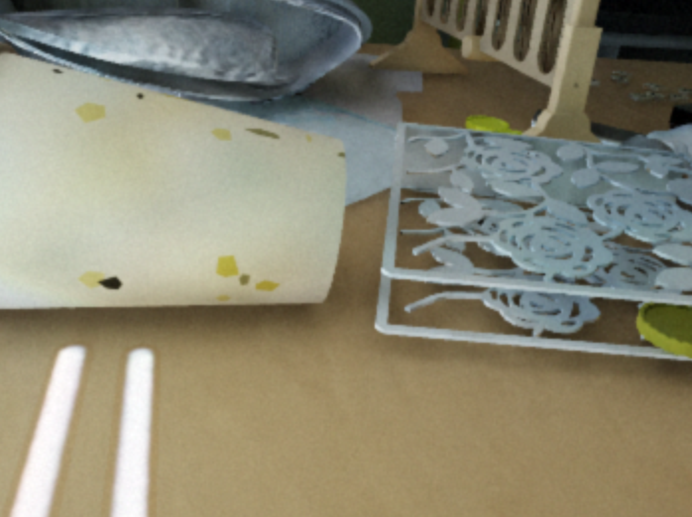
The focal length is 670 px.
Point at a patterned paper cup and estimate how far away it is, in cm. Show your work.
Location: (207, 216)
Opposite edges: (139, 87), (139, 306)
Apparent size = 306 − 87 = 219 px
True size ≈ 6.9 cm
Distance = focal length × true size / apparent size = 670 × 6.9 / 219 = 21.1 cm
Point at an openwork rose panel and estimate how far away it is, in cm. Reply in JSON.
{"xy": [445, 163], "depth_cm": 36.1}
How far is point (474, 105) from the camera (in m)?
0.56
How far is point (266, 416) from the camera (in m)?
0.20
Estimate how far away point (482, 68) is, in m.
0.70
